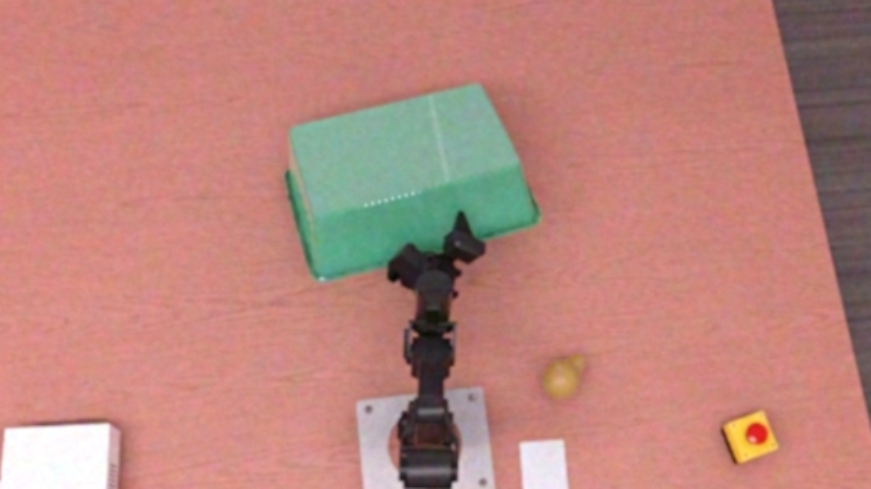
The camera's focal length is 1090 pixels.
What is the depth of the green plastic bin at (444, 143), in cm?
194.4
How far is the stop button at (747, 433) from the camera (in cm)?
183.4
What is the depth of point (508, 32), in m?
2.16
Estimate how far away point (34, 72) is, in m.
2.02
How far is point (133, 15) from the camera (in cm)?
207.7
